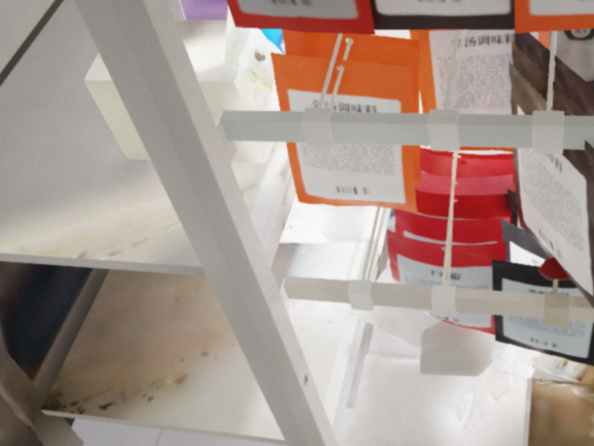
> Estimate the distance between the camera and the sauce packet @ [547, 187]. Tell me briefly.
Roughly 82.6cm from the viewpoint.
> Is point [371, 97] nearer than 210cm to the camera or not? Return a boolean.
true
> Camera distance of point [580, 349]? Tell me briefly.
107.2cm or so.
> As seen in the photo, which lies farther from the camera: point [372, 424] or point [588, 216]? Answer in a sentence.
I'd go with point [372, 424].
